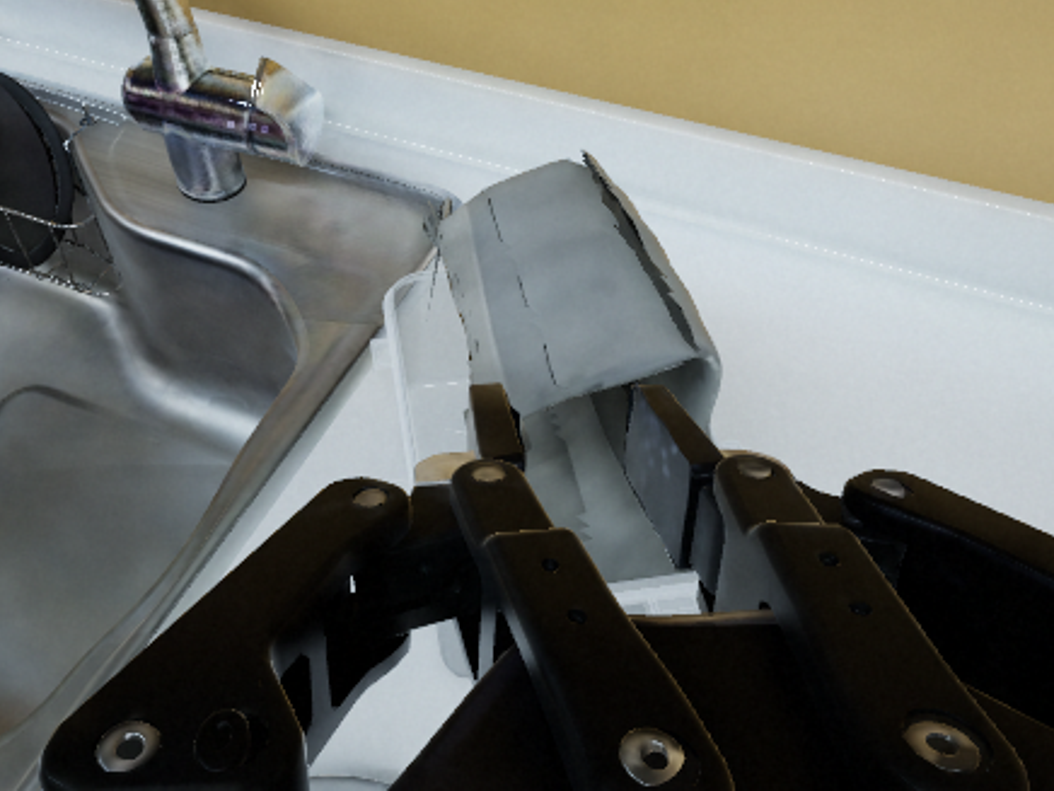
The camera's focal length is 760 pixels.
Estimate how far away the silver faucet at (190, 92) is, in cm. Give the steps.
Real size ≈ 11.6 cm
Edge pixels: (153, 36), (246, 176)
Apparent size = sqrt((246 - 153)^2 + (176 - 36)^2) = 168 px
Depth = focal length * real size / apparent size = 760 * 11.6 / 168 = 52.5 cm
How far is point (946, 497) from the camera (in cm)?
11.2
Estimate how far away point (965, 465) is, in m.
0.398
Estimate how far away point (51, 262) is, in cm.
75.6
